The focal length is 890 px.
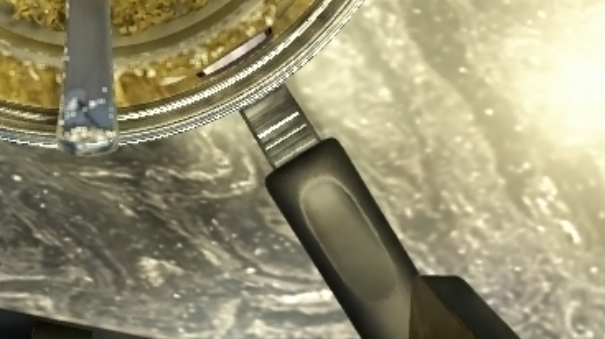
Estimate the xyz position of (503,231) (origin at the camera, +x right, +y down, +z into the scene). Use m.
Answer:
(0.079, 0.025, 0.368)

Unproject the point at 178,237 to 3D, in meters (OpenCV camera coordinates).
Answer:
(-0.048, 0.027, 0.346)

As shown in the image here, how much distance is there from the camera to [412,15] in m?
0.336

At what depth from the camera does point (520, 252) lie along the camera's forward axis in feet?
1.219

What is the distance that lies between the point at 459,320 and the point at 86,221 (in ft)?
0.823

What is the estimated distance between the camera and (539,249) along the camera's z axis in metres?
0.373

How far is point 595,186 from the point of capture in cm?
36.8

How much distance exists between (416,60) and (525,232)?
85mm

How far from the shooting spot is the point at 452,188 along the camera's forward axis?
0.359 metres

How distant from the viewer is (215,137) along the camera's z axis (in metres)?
0.337

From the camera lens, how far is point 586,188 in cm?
36.8

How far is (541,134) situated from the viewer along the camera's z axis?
358 millimetres

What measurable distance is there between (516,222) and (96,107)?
19.8cm

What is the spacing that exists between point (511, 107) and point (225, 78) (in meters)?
0.152
